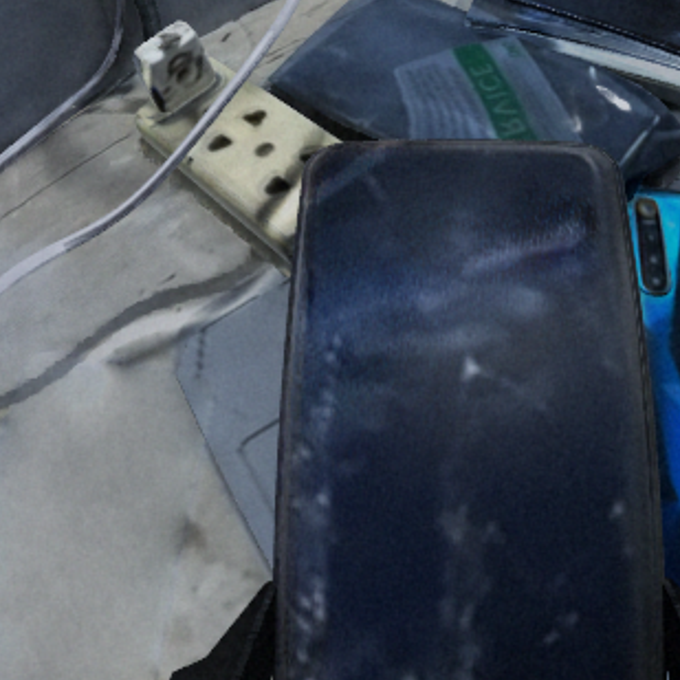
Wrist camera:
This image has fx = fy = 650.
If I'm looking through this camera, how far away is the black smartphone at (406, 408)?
14.4 cm
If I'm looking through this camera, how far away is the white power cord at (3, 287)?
20.7 cm
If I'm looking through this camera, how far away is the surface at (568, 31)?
24.0 cm
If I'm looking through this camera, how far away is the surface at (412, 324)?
15.1 cm
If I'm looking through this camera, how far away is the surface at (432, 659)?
12.3 cm
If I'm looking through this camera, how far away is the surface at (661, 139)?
22.1 cm
